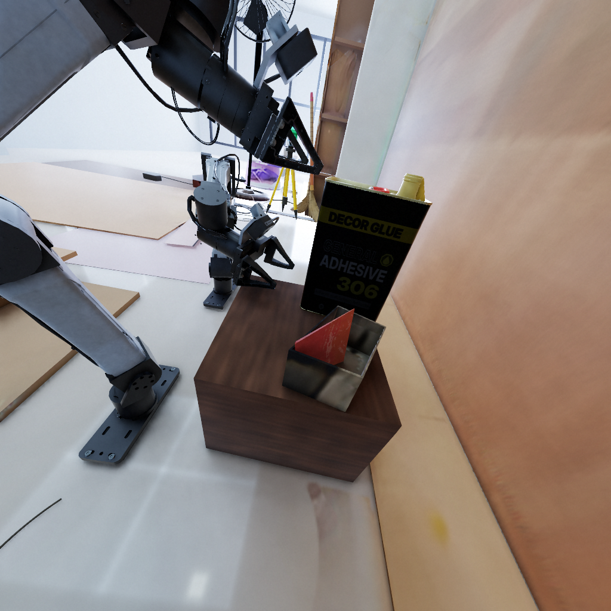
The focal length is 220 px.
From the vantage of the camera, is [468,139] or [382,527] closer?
[382,527]

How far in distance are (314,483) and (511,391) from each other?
423 millimetres

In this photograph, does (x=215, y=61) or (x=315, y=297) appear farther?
(x=315, y=297)

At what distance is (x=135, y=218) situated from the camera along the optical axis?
1.260 metres

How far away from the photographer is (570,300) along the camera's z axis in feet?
1.200

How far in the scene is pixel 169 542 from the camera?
12.68 inches

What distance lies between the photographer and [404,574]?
1.093ft

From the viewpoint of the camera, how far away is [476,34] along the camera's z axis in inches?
30.40

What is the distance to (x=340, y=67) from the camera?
4.973 ft

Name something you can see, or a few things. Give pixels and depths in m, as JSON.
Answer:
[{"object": "thin red panel", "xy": [329, 341], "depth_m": 0.303}, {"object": "small open-topped box", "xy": [331, 384], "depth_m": 0.279}, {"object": "yellow tripod", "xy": [284, 201], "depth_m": 1.845}]

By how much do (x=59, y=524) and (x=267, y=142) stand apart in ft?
1.958

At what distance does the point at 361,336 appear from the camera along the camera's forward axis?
37.5cm

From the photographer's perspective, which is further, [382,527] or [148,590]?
[382,527]

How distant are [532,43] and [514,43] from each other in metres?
0.087

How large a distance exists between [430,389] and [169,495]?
25.59 inches

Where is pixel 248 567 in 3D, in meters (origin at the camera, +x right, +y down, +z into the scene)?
(-0.082, 0.378, 0.316)

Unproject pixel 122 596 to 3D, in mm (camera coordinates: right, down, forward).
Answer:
(-234, 371, 279)

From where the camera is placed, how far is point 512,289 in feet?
1.537
